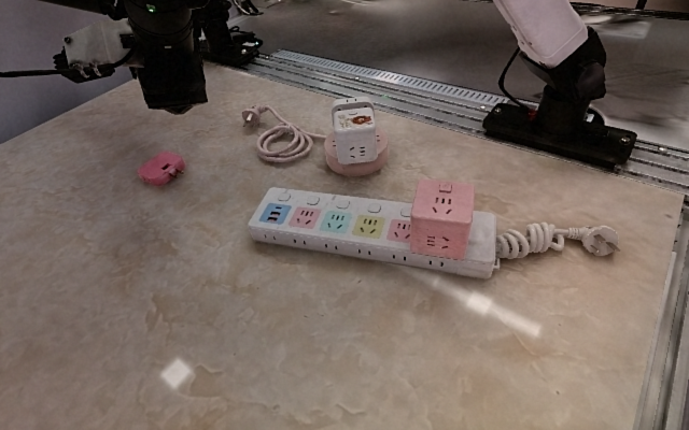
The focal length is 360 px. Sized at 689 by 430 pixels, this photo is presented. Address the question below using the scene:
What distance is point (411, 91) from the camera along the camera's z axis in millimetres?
711

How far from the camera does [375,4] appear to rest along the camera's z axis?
42.65 inches

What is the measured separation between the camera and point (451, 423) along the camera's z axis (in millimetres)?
315

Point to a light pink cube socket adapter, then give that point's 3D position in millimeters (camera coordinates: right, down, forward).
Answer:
(445, 208), at (102, -7, 367)

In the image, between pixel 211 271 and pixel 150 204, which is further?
pixel 150 204

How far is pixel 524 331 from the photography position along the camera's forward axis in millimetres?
363

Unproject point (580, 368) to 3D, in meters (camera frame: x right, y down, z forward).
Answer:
(0.217, 0.141, 0.334)

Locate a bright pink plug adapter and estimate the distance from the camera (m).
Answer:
[155, 170], 0.600 m

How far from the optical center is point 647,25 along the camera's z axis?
0.781 meters

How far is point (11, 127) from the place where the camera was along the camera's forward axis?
0.831m

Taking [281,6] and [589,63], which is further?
[281,6]

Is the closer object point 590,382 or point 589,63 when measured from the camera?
point 590,382

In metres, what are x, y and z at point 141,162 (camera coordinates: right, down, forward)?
(-0.363, -0.093, 0.651)

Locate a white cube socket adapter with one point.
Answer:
[349, 129]

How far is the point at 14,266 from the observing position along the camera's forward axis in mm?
508

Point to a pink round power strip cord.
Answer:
[254, 113]

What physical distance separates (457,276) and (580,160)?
0.928 feet

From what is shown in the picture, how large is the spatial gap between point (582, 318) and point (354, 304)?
23.1cm

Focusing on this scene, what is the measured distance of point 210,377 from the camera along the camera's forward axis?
367 mm

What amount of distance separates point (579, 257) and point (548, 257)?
33 mm

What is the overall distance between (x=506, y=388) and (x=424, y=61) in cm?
67.1

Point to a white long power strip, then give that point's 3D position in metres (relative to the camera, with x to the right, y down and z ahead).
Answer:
(361,217), at (0.021, 0.003, 0.453)
